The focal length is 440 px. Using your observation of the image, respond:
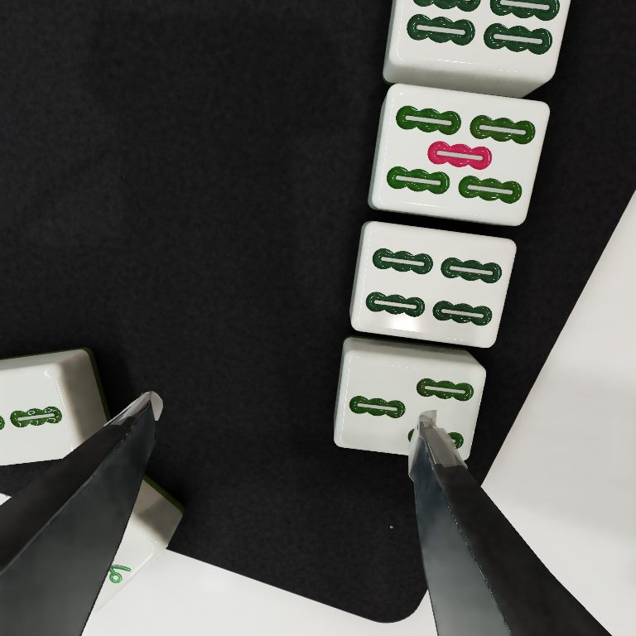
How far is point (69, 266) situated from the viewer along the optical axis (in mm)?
154

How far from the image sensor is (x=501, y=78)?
11.8cm

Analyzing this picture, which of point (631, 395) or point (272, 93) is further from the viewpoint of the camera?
point (631, 395)

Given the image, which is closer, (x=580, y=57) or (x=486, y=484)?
(x=580, y=57)

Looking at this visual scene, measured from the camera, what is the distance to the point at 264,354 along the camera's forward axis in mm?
158

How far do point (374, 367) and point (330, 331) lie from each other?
0.088 ft

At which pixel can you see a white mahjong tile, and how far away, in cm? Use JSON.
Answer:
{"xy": [411, 268], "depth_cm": 12.7}

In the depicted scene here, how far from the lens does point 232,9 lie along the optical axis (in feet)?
0.439

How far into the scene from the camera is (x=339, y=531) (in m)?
0.174

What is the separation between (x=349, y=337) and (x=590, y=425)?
0.099m

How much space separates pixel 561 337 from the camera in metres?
0.158

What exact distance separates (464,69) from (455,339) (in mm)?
74

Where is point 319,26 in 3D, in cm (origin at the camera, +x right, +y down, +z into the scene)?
(0.0, -8.9, 13.4)

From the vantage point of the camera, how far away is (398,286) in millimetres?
129

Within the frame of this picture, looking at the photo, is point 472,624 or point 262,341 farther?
point 262,341

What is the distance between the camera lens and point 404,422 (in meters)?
0.138

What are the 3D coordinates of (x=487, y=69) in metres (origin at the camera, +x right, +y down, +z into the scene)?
(0.045, -0.065, 0.116)

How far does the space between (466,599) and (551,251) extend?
11.3cm
